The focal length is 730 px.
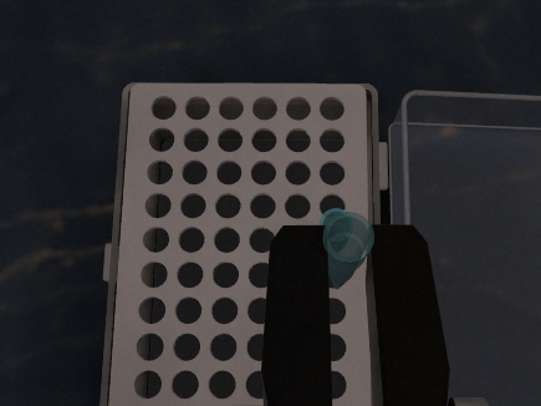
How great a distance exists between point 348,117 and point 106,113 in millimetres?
112

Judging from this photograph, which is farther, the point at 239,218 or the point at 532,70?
the point at 532,70

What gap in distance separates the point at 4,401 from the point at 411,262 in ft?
0.634

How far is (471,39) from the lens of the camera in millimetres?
294

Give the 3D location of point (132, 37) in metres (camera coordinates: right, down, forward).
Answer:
(-0.056, -0.067, 0.302)

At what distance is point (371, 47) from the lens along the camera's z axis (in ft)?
0.970

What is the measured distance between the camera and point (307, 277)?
0.422ft

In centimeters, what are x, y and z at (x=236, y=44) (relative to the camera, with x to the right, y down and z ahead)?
(-1.4, -6.5, 29.9)

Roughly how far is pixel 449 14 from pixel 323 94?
0.099 metres

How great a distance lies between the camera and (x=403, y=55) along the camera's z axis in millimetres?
294

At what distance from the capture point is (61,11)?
306 mm

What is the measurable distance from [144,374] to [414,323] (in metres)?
0.168

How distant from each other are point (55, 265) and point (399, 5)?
17.2 cm

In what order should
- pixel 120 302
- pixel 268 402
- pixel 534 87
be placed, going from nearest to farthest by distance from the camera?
pixel 268 402, pixel 120 302, pixel 534 87

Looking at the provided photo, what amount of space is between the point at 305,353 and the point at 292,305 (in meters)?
0.011

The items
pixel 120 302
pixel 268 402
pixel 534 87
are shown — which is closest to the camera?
pixel 268 402

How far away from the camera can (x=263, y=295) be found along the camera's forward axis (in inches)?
8.50

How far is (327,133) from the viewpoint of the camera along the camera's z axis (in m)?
0.281

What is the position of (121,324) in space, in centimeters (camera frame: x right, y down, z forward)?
(-4.3, 3.5, 21.6)

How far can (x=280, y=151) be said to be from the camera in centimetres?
22.6

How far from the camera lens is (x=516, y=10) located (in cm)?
29.7

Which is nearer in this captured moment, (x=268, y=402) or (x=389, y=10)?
(x=268, y=402)

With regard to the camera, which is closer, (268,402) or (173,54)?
(268,402)
